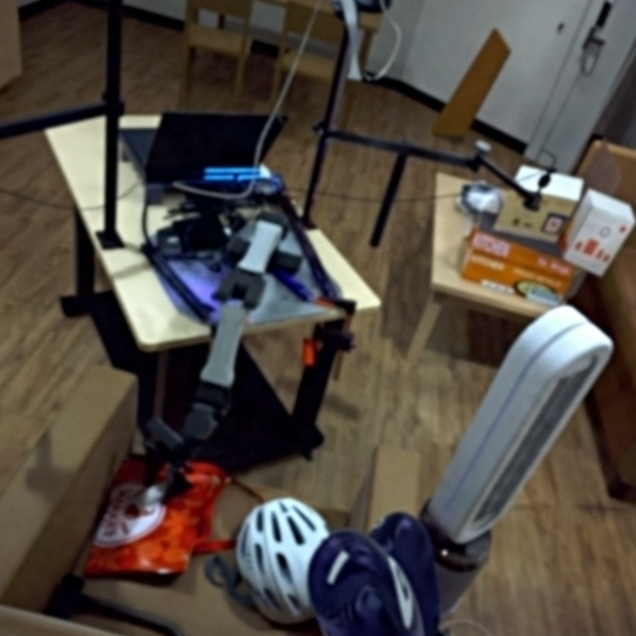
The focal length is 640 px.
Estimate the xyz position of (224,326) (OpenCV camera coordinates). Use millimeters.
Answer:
(-204, 19, 1388)

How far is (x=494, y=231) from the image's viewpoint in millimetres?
2577

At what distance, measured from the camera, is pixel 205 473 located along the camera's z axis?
58.77 inches

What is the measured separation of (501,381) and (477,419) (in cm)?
13.3

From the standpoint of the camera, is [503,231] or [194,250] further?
[503,231]

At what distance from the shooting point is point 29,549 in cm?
106.3

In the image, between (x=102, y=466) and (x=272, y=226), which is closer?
(x=102, y=466)

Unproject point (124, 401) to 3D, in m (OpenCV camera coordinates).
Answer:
(-0.414, 0.178, 1.362)

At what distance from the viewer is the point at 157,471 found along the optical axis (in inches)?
56.77

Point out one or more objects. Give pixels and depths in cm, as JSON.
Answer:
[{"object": "white helmet", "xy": [279, 581], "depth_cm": 125.3}, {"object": "laptop", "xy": [179, 142], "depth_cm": 174.4}, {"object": "white tower fan", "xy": [472, 497], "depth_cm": 153.1}, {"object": "red shopping bag", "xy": [156, 549], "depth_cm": 131.1}, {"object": "small flat strip", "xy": [143, 501], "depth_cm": 139.7}]

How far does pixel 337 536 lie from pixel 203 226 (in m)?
1.186

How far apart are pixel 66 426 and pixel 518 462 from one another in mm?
1026

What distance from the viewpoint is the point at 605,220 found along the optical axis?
2.384 m

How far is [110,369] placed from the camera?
4.626 ft

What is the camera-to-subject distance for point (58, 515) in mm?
1143

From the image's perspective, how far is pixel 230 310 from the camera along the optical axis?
1384 millimetres

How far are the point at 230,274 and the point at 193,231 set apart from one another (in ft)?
1.195

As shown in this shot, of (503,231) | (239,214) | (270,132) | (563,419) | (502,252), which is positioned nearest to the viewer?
(563,419)
